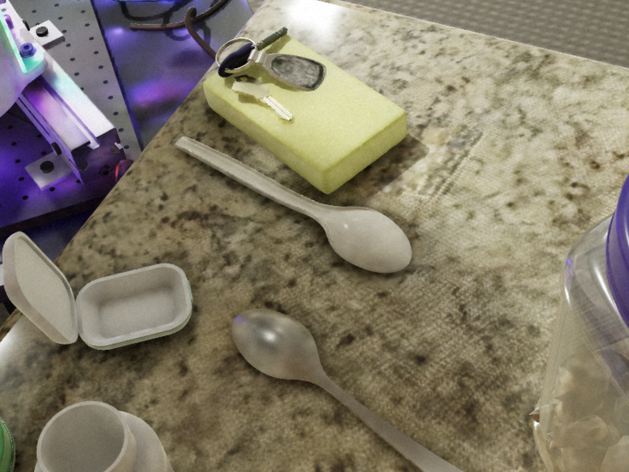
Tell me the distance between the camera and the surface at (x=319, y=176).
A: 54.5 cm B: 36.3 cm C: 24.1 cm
A: 54.5 cm
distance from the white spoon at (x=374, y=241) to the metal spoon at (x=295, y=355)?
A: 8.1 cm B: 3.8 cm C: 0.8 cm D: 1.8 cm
A: 8.1 cm
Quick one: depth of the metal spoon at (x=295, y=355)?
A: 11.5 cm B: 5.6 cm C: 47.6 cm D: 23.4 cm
C: 47.6 cm
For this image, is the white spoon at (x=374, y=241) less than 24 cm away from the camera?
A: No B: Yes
A: No
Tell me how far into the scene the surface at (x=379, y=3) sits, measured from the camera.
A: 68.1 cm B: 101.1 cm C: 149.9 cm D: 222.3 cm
D: 222.3 cm
